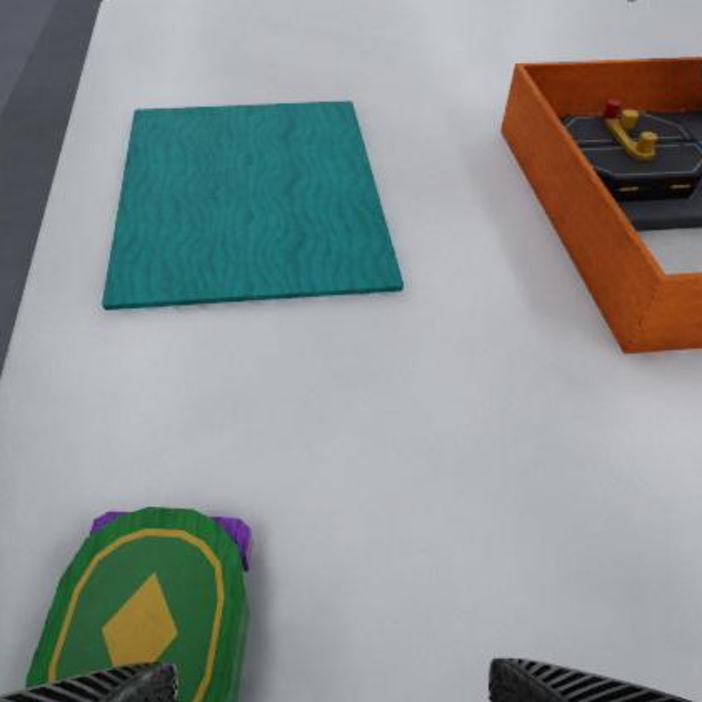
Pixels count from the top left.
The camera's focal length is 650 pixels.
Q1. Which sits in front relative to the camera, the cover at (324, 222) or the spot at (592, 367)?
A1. spot at (592, 367)

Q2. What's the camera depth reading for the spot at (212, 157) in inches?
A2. 16.8

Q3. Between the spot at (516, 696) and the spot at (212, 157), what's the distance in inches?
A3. 14.8

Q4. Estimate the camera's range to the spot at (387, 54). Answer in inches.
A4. 21.9

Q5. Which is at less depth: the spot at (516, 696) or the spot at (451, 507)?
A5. spot at (516, 696)

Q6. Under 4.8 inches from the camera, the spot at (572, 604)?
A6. No

